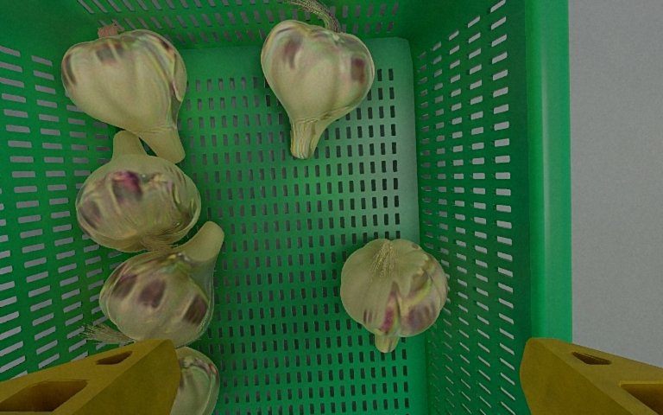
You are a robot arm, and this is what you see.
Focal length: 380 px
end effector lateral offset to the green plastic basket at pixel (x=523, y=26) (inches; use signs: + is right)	2.8
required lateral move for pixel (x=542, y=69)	right
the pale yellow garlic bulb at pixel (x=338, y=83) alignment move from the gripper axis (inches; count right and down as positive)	-0.2, -1.9
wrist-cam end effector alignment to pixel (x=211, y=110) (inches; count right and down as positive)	-3.5, -0.9
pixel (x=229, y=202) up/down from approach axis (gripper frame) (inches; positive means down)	1.3
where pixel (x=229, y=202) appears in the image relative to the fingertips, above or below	above
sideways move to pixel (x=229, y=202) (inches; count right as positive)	-3.1
